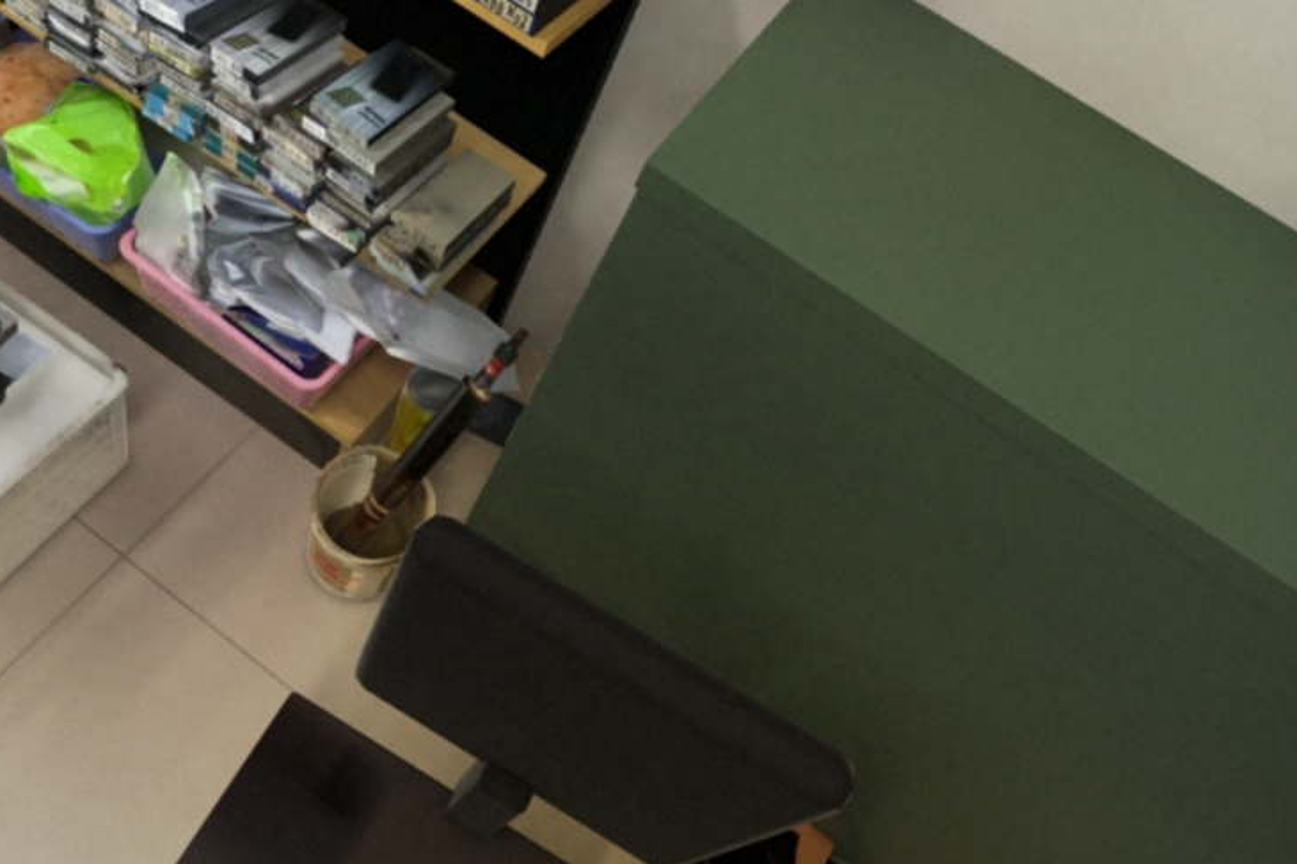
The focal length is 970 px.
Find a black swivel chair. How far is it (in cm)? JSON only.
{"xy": [537, 644], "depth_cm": 66.7}
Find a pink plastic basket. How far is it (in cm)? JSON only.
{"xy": [171, 296], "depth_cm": 145.0}
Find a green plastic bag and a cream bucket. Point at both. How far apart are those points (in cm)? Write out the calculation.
Green plastic bag: pixel (52, 159), depth ≈ 135.8 cm
Cream bucket: pixel (366, 552), depth ≈ 152.8 cm
Difference across the image ≈ 72.4 cm
Depth difference = 152.8 - 135.8 = 17.0 cm
Distance = √(difference across the image² + depth difference²) = √(72.4² + 17.0²) = 74.4 cm
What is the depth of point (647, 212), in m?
0.824
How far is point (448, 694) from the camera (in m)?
0.808
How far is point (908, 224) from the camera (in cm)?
83.6
